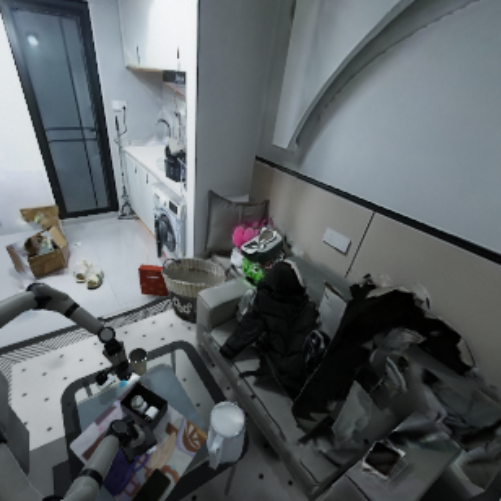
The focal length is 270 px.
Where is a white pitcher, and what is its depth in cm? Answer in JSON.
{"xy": [220, 436], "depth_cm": 96.3}
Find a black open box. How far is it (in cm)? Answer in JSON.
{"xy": [155, 400], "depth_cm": 126.0}
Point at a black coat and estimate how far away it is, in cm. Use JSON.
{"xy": [357, 339], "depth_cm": 122.5}
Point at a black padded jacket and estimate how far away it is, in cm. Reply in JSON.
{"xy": [280, 344], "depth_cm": 149.8}
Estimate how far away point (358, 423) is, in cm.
109.9
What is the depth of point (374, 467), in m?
1.008
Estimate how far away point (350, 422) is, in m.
1.114
